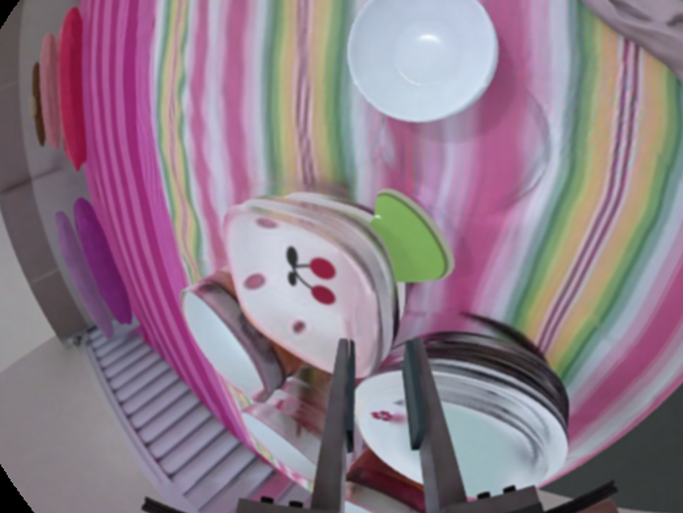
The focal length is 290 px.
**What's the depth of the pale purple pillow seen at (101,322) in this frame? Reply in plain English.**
The distance between the camera and the pale purple pillow seen at (101,322) comes out to 114.7 cm.

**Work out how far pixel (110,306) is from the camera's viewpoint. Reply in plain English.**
The z-distance from the camera to pixel (110,306) is 115.1 cm.

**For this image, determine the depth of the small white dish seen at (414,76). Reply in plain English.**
The camera is separated from the small white dish seen at (414,76) by 13.2 cm.

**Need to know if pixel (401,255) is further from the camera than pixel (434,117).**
yes

